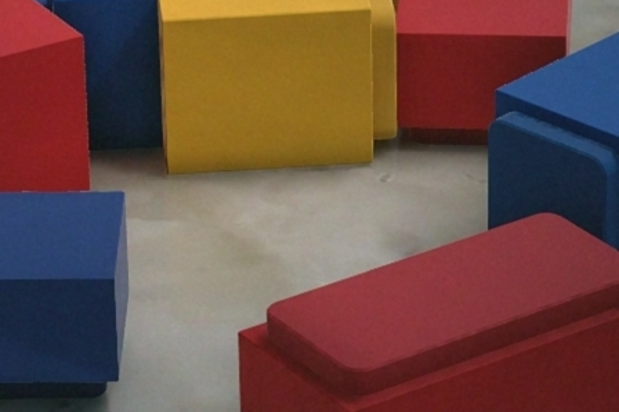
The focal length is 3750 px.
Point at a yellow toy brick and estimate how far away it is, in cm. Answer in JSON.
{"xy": [272, 35], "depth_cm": 68.4}
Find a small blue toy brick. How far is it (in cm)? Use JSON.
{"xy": [42, 273], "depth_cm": 61.2}
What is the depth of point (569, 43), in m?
0.726
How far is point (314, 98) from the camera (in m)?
0.690
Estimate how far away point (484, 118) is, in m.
0.695
